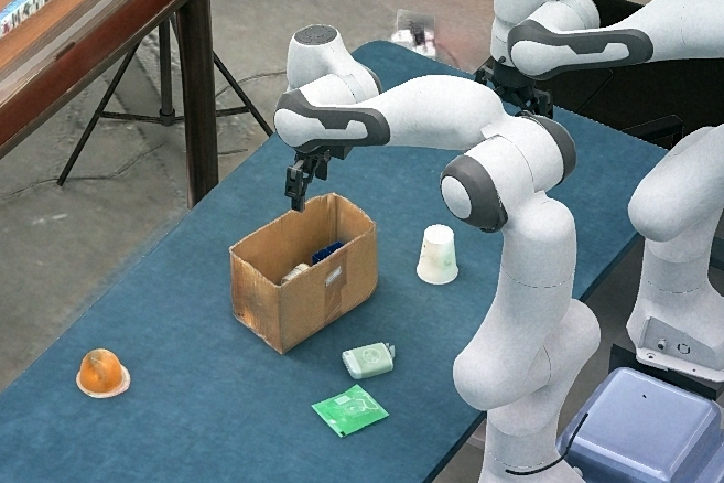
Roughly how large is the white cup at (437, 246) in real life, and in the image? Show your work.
Physical size ≈ 10.5 cm
Opposite edges: (437, 224), (437, 284)
Size in the image = 284 - 224 = 60 px
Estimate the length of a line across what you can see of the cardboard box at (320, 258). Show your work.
Physical size ≈ 29.7 cm
Opposite edges: (233, 315), (376, 222)
Size in the image = √((376 - 233)² + (315 - 222)²) = 171 px
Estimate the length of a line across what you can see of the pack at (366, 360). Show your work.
Physical size ≈ 8.9 cm
Opposite edges: (346, 366), (394, 354)
Size in the image = √((394 - 346)² + (366 - 354)²) = 49 px
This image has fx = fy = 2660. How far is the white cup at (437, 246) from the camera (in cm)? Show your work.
Depth = focal length · physical size / size in the image = 2660 · 10.5 / 60 = 465.5 cm
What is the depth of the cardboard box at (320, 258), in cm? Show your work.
Depth = focal length · physical size / size in the image = 2660 · 29.7 / 171 = 462.0 cm
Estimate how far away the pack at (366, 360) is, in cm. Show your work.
Depth = focal length · physical size / size in the image = 2660 · 8.9 / 49 = 483.1 cm
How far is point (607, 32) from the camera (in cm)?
418.9
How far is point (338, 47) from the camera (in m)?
4.190
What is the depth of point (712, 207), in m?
4.304
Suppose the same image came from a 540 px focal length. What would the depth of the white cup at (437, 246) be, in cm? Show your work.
Depth = focal length · physical size / size in the image = 540 · 10.5 / 60 = 94.5 cm
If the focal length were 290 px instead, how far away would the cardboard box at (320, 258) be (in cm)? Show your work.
Depth = focal length · physical size / size in the image = 290 · 29.7 / 171 = 50.4 cm
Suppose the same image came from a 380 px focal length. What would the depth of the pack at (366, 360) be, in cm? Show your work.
Depth = focal length · physical size / size in the image = 380 · 8.9 / 49 = 69.0 cm
